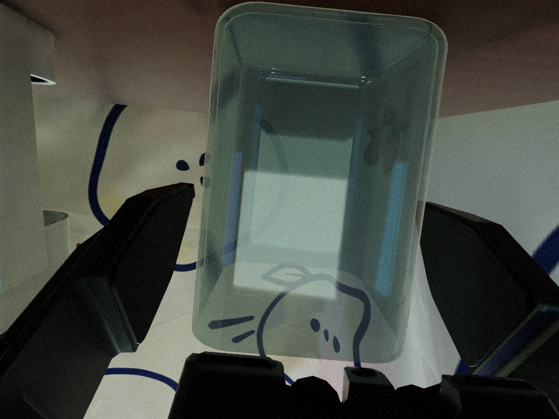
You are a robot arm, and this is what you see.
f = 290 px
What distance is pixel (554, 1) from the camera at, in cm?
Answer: 6.7cm
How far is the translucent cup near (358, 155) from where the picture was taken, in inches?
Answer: 3.2in
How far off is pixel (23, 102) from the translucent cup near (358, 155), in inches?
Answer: 4.6in
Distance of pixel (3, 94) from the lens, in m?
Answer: 0.096m
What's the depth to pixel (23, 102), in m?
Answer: 0.105m
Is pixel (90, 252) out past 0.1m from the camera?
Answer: no
